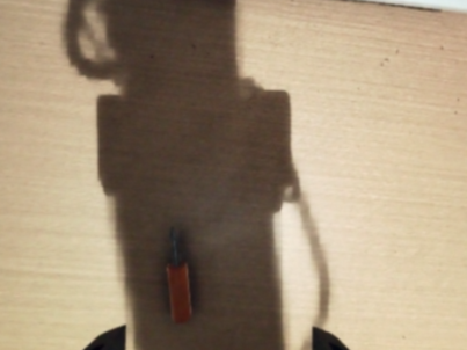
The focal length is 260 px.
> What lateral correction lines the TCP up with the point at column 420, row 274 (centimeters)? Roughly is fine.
right: 13 centimetres
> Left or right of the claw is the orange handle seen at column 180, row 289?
left
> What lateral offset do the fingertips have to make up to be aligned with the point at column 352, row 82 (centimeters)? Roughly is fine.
right: 8 centimetres
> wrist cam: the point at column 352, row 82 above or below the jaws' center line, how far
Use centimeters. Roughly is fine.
up: 11 centimetres
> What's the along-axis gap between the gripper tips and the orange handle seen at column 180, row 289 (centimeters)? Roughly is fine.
approximately 6 centimetres
